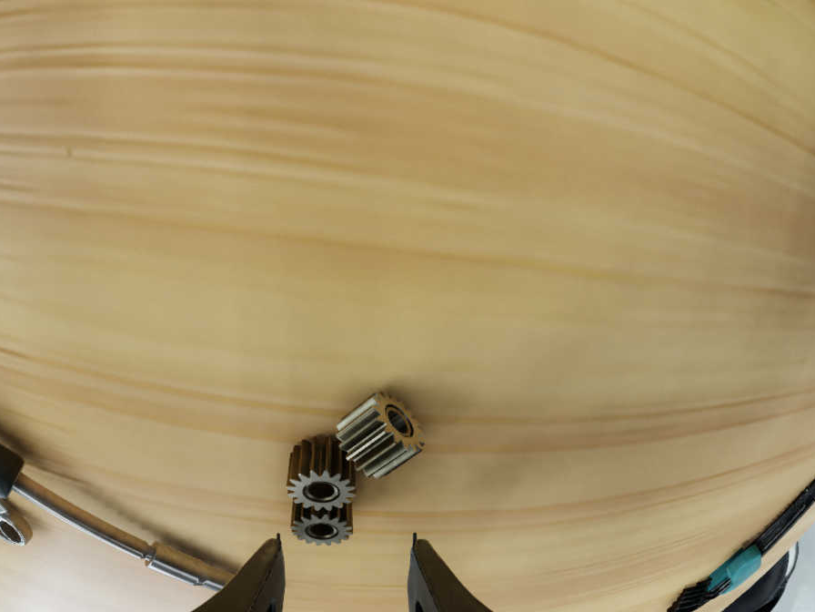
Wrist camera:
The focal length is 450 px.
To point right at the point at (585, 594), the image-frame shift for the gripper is down.
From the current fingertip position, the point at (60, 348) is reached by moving 80 mm left, 60 mm up and 6 mm forward.
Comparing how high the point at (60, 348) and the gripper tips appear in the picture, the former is higher.
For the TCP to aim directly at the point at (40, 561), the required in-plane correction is 167 mm left and 91 mm down.
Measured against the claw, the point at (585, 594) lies right.
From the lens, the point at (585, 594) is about 171 mm away.
